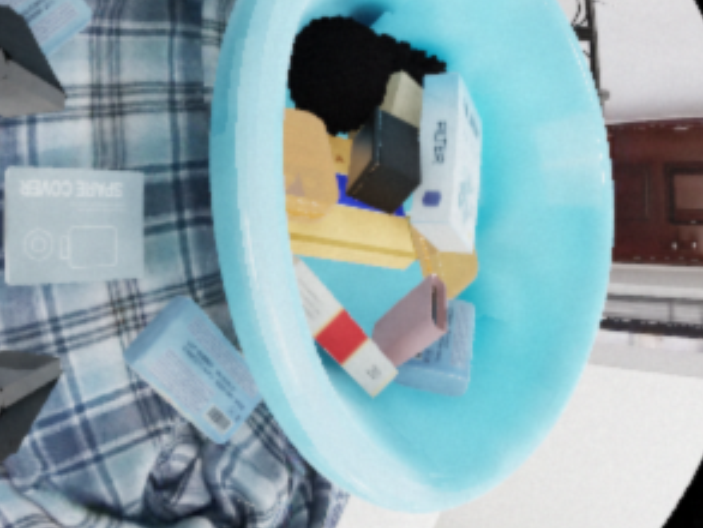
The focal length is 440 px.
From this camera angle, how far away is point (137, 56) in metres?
0.182

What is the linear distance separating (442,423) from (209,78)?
0.757 ft

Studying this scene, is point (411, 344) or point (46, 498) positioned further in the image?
point (411, 344)

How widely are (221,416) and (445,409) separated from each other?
0.427ft

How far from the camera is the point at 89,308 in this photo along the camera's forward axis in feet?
0.569

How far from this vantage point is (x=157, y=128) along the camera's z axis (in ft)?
0.633

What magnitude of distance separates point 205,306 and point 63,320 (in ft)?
0.250

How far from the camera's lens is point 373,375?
228 millimetres

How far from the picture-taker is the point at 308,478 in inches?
10.44

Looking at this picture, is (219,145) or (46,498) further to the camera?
(46,498)

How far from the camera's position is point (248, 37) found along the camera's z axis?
0.103 meters

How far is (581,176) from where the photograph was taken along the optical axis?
0.303 metres

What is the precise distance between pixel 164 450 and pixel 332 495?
0.386ft

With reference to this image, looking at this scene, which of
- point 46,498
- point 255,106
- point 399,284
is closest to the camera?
point 255,106

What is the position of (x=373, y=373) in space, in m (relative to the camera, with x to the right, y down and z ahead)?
(0.012, 0.057, 0.227)

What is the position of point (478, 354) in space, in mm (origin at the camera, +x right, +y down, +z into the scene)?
(92, 63, 302)

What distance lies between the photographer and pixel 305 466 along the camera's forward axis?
10.17 inches
